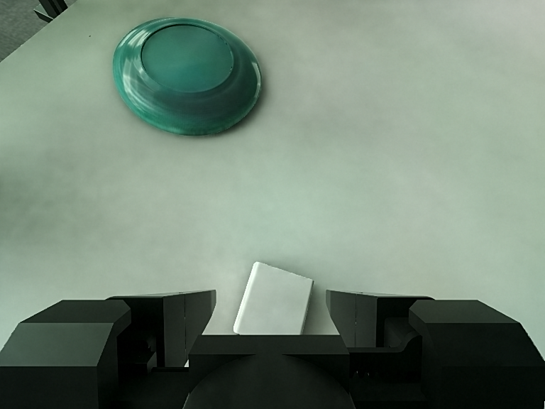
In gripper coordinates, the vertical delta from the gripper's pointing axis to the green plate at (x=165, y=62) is 220 mm up.
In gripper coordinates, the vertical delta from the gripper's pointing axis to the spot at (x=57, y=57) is 228 mm up.
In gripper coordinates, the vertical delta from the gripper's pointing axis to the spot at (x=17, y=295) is 14 mm down.
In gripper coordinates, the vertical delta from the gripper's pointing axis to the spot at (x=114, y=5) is 317 mm up.
